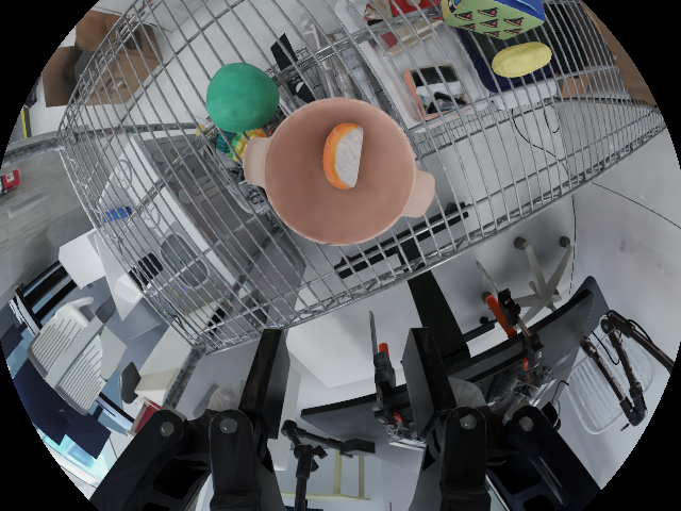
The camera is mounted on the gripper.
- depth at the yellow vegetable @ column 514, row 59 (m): 0.132
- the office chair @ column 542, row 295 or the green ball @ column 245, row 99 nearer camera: green ball
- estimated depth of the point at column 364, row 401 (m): 0.366
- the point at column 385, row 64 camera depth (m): 0.479
